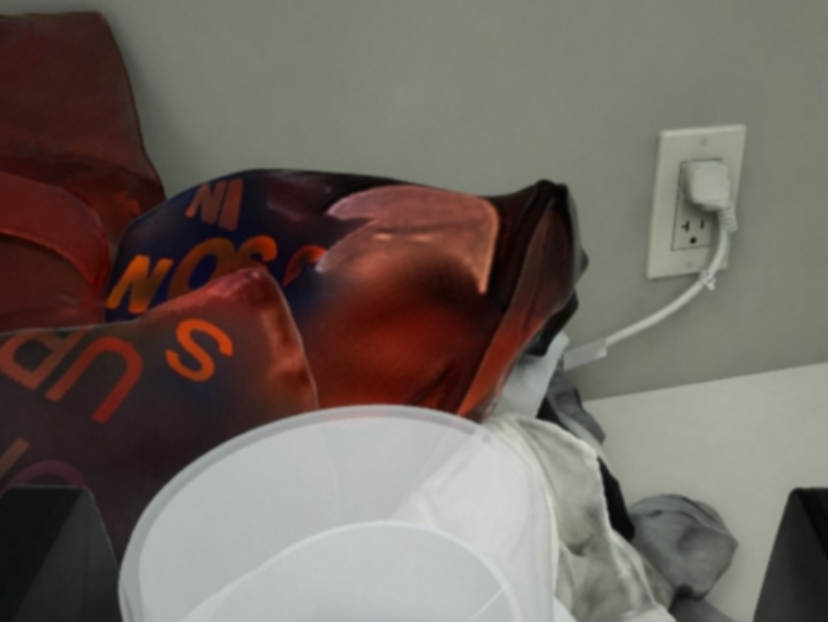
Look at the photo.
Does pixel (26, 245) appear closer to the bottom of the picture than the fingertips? no
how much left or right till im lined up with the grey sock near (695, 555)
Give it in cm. 12.6cm right
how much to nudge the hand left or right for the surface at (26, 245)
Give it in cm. 18.3cm left
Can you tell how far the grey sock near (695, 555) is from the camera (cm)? about 47.3cm
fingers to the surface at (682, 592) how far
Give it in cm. about 41.0cm
